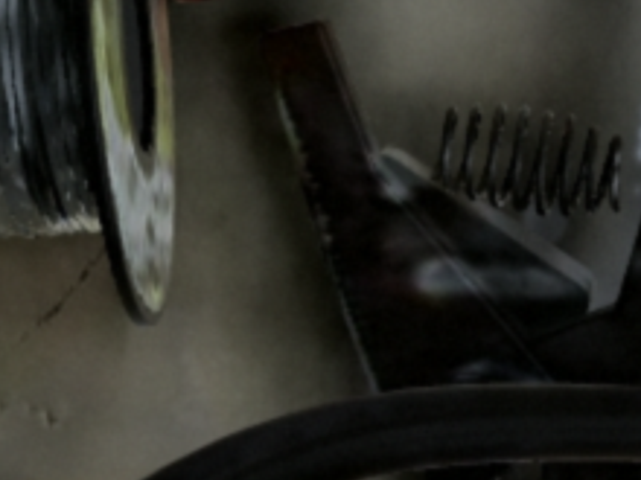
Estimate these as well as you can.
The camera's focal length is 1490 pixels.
farther from viewpoint the point at (327, 437) vs the point at (42, 248): The point at (42, 248)
the point at (316, 330) distance to camera: 17.4 centimetres
the point at (601, 234) vs the point at (354, 443) closest: The point at (354, 443)
camera-to-point at (622, 222) distance: 17.1 centimetres
direct distance the point at (42, 248)–the point at (354, 443): 6.1 centimetres
